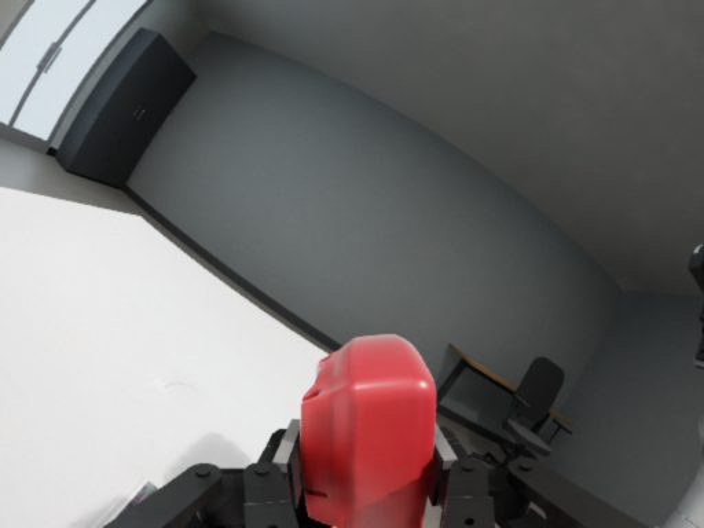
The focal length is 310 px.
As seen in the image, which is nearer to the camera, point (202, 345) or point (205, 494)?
point (205, 494)

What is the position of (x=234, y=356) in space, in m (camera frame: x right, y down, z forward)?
(-0.158, 0.124, 0.380)

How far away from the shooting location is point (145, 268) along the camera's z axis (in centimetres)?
42.2

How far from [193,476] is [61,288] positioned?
0.306 m

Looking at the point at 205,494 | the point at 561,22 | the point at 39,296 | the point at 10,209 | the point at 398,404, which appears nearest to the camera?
the point at 205,494

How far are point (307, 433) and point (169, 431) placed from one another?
17.6cm

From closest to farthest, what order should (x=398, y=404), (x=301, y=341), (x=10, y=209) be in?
(x=398, y=404)
(x=10, y=209)
(x=301, y=341)

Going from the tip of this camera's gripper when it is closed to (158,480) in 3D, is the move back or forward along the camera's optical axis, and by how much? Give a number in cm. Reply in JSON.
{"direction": "forward", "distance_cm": 2.3}

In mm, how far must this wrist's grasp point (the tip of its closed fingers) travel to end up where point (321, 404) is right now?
38

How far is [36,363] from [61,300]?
4.04 inches

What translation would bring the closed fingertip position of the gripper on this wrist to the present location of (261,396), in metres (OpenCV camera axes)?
(-0.112, 0.081, 0.216)

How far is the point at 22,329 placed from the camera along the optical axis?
14.3cm

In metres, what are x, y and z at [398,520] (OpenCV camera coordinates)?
(0.017, 0.097, 0.088)

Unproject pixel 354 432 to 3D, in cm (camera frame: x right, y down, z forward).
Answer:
(0.1, 5.4, 8.9)

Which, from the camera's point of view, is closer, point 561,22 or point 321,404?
point 321,404

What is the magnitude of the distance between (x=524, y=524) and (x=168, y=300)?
461 mm

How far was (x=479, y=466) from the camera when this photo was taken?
7.7 cm

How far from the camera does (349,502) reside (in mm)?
88

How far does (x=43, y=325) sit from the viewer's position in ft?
0.549

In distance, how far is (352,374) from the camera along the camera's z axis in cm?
10.0

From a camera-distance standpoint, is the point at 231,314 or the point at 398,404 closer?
the point at 398,404

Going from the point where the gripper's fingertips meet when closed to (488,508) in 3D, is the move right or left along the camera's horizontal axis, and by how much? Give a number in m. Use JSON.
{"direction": "right", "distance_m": 0.028}

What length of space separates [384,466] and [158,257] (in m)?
0.566

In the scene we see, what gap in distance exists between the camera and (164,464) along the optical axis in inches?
6.19

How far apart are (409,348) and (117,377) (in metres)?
0.245

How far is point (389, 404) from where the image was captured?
0.293 ft

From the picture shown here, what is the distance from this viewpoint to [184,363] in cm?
29.0
